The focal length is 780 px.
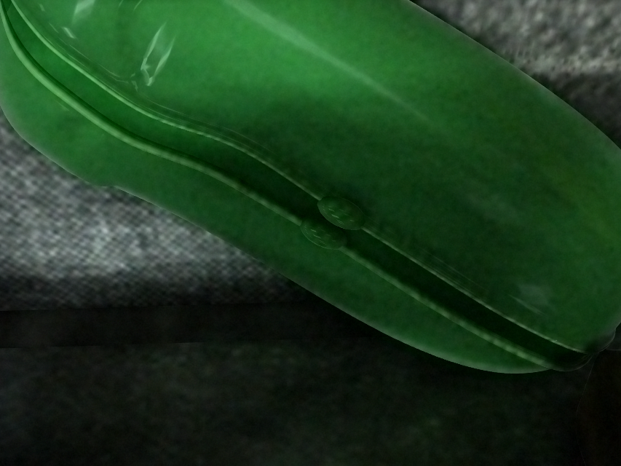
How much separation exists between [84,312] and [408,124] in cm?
6.5

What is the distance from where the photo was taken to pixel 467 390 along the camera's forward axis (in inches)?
4.44

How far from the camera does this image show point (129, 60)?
7.4cm

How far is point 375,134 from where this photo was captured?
0.081 m

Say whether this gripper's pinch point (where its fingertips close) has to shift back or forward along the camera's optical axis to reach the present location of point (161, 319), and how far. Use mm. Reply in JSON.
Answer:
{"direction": "forward", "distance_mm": 21}

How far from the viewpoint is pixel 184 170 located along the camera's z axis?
8.2 centimetres

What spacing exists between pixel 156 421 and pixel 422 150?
0.185 feet

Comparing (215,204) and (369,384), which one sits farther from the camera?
(369,384)

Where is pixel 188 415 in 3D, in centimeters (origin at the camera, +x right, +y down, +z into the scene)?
(-1.7, 2.6, 11.1)

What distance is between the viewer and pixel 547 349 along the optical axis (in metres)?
0.094

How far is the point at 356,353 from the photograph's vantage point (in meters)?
0.118

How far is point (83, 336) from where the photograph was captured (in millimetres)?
120

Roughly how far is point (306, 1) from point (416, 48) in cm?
1.3

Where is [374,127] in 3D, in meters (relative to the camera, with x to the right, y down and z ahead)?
(0.007, -0.011, 0.080)

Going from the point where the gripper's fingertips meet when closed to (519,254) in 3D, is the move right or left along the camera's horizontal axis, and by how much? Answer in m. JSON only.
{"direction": "right", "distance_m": 0.028}

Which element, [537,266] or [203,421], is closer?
[537,266]

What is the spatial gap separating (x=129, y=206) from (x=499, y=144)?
0.170 ft

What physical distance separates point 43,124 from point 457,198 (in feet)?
0.143

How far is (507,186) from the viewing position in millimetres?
85

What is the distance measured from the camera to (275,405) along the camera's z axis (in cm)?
11.2

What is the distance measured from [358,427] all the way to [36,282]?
53mm

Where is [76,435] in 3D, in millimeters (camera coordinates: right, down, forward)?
(-33, 29, 109)

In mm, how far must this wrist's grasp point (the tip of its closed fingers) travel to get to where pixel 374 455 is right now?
19

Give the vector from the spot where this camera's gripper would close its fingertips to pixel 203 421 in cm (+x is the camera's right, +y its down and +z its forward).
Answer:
(-1.0, 0.8, 1.1)
